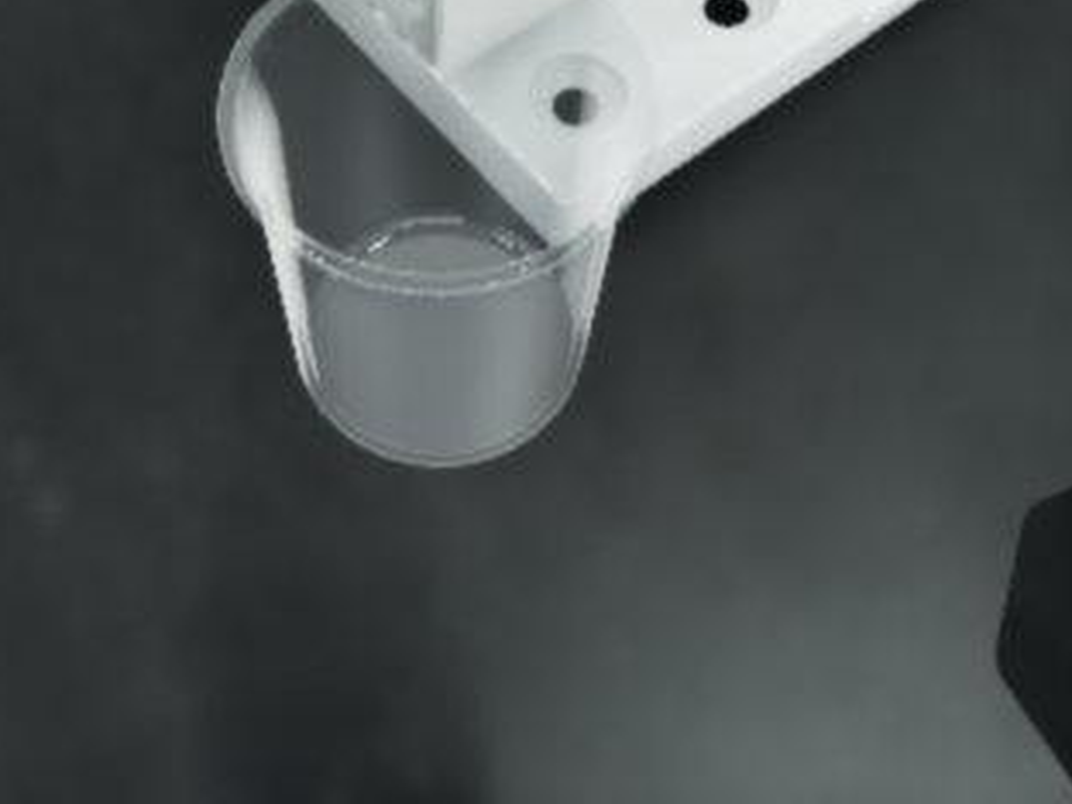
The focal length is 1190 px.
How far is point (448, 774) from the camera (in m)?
0.15
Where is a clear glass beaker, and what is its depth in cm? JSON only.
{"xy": [451, 293], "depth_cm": 11.8}
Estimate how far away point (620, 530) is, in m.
0.17
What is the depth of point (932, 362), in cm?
17.9
